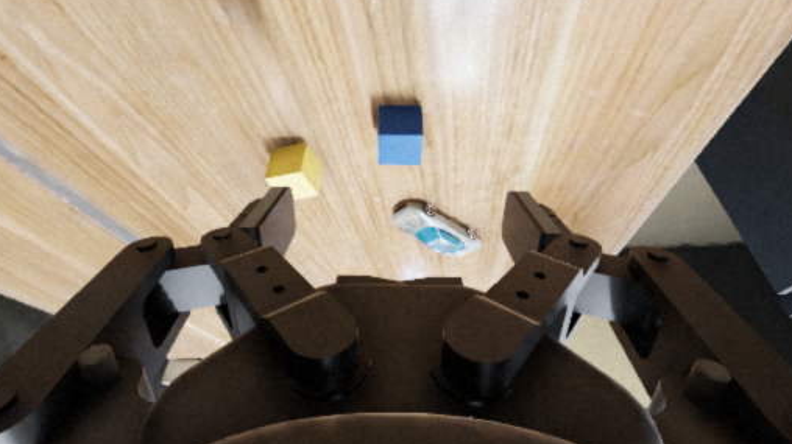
Question: Left or right of the gripper: the grey toy car seen at (437, 225)? Use a full sentence.
Answer: To line up with the grey toy car seen at (437, 225), the gripper must shift right.

Question: How should I move, left or right, to get my gripper in line with the yellow block seen at (301, 170)? Use a full sentence.
Answer: For alignment with the yellow block seen at (301, 170), the direction of travel is left.

Question: Does the surface at (668, 100) appear on the left or right relative to the tool tip? Use a full sentence.
Answer: With the gripper as reference, the surface at (668, 100) sits to the right.

Question: How far laterally do the gripper fingers have to travel to be aligned with the surface at (390, 209)? Use a full sentence.
Answer: The sideways correction needed to align the end effector with the surface at (390, 209) is 0.6 cm left.

Question: lateral offset of the blue block seen at (395, 144) from the end effector's fingertips. Use a full sentence.
Answer: To line the gripper up with the blue block seen at (395, 144), it needs to move 0.2 cm left.

Question: How far in front of the end effector tip, along its axis, is the yellow block seen at (301, 170)? Use a full sentence.
Answer: The forward offset of the yellow block seen at (301, 170) from the gripper's fingertips along the approach axis is 7.5 cm.

